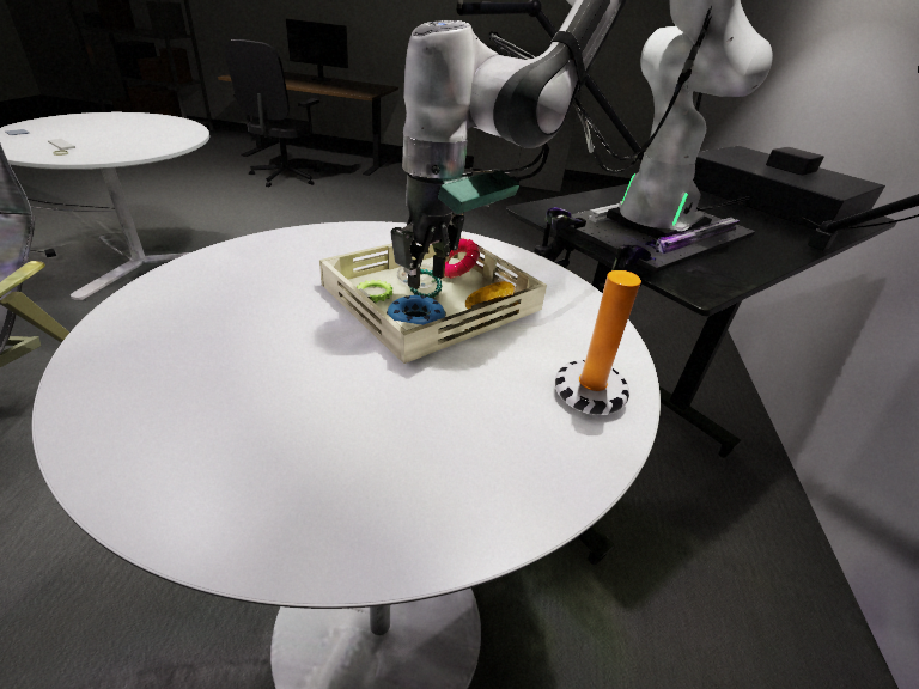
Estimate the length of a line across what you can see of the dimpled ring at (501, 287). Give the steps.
Actual size ≈ 8.5 cm
Edge pixels: (465, 301), (514, 285)
Apparent size = sqrt((514 - 465)^2 + (301 - 285)^2) = 52 px
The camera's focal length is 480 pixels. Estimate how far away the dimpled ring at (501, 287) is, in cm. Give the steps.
Distance = focal length * actual size / apparent size = 480 * 8.5 / 52 = 78.5 cm
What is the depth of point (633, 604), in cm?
153.2
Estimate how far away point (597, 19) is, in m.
0.597
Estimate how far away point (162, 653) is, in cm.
131.3
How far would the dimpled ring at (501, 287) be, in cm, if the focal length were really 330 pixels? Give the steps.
Distance = focal length * actual size / apparent size = 330 * 8.5 / 52 = 53.9 cm
